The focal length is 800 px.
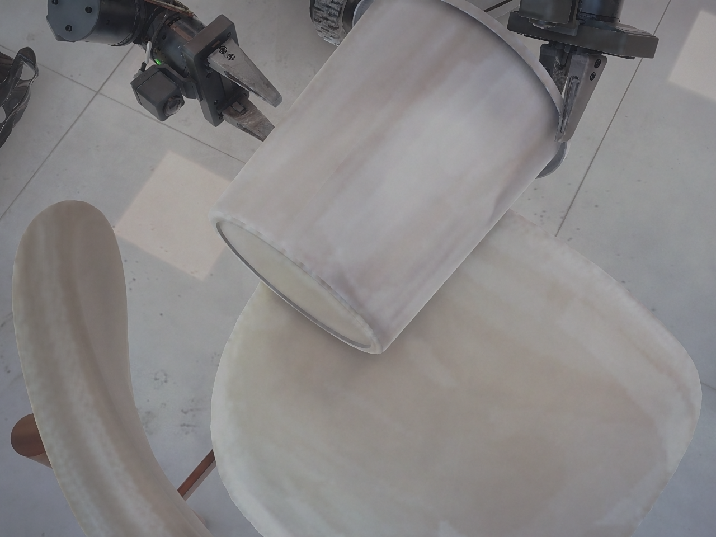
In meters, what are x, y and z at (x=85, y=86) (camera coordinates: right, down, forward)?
(-0.467, -0.312, 1.365)

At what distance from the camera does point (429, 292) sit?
0.644 m

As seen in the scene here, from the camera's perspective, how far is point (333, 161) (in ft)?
1.936

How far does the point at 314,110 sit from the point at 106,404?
1.089 ft

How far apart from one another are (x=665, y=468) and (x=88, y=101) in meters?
1.082

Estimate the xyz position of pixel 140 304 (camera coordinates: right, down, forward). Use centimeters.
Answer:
(-33.4, 5.4, 121.8)

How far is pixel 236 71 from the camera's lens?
0.679m

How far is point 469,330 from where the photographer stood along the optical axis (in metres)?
0.734

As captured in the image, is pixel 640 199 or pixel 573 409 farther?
pixel 640 199

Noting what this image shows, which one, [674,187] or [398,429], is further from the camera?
[674,187]

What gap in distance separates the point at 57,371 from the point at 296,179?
272mm

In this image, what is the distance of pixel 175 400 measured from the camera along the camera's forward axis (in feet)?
3.814

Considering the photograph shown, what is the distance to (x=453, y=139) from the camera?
1.974 ft

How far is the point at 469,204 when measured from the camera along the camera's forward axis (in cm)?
62.1

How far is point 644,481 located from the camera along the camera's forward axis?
69.5 centimetres

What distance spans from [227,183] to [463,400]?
708 mm

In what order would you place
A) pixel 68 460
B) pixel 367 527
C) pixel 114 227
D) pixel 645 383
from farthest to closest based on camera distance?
pixel 114 227, pixel 645 383, pixel 367 527, pixel 68 460
